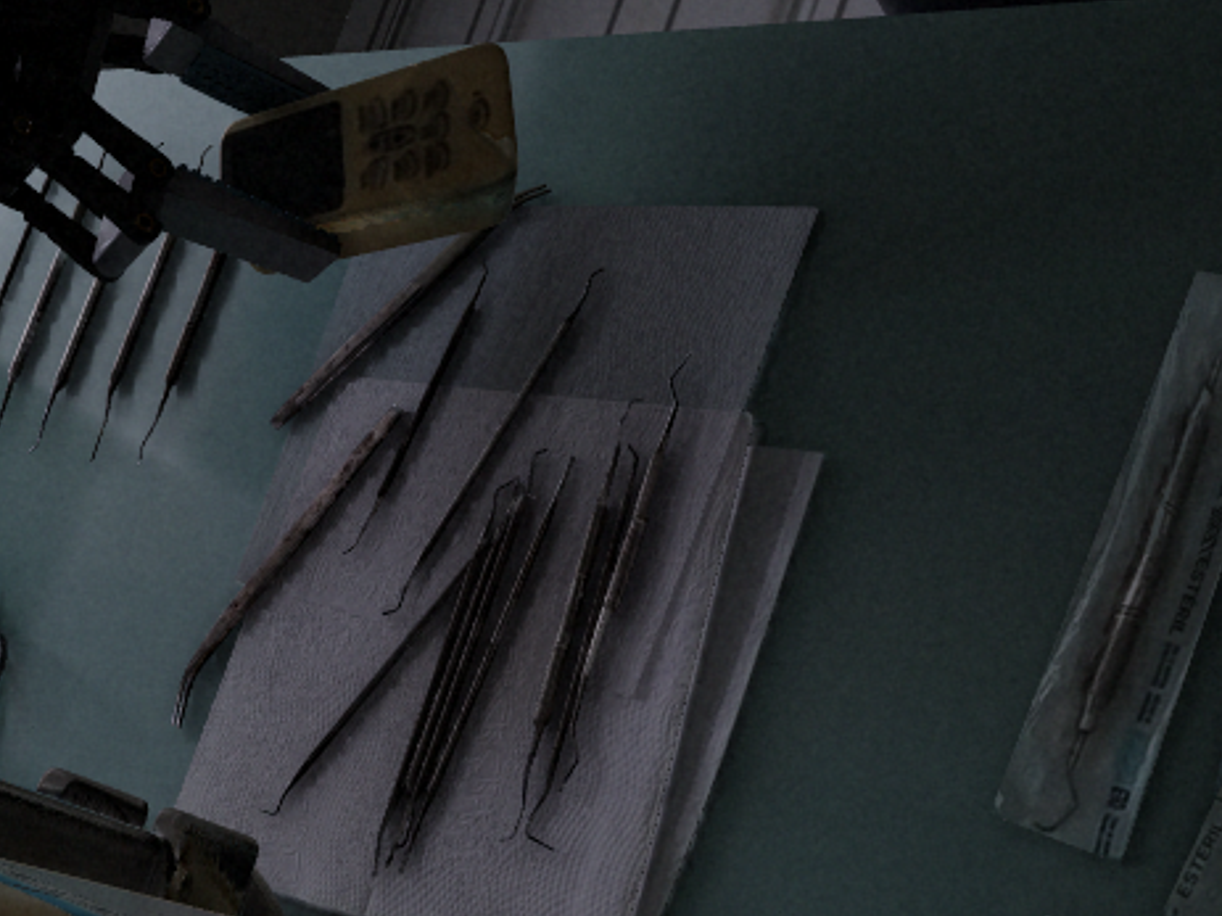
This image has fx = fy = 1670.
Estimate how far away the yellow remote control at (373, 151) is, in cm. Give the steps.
Actual size ≈ 5.5 cm
Opposite edges: (353, 84), (403, 245)
Size in the image = √((403 - 353)² + (245 - 84)²) = 169 px
Depth = focal length × actual size / size in the image = 1670 × 5.5 / 169 = 54.3 cm
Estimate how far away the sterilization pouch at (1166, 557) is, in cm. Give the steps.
Actual size ≈ 3.8 cm
Opposite edges: (1098, 531), (1219, 577)
Size in the image = √((1219 - 1098)² + (577 - 531)²) = 129 px
Depth = focal length × actual size / size in the image = 1670 × 3.8 / 129 = 49.2 cm
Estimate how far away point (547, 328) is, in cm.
68.3
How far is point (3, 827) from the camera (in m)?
0.441
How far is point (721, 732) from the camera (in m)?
0.579
